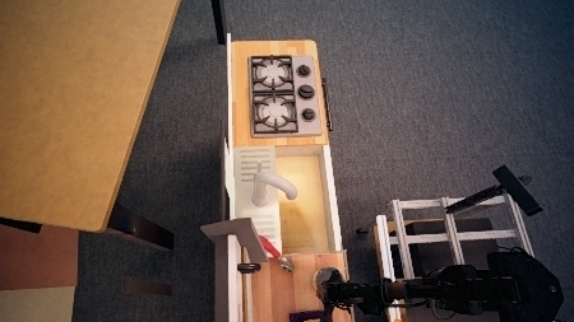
1. Which is at less depth: the spoon at (286, 266) or the tap spout at (288, 187)?
The tap spout.
2. Which is at less depth: point (198, 120) or point (202, 250)?
Point (202, 250).
3. Which is at less depth: point (487, 185) or point (306, 260)?
Point (306, 260).
4. Which is at less depth: point (257, 38) or point (302, 116)?
Point (302, 116).
5. Report the depth value at point (422, 49).
Around 1.83 m.
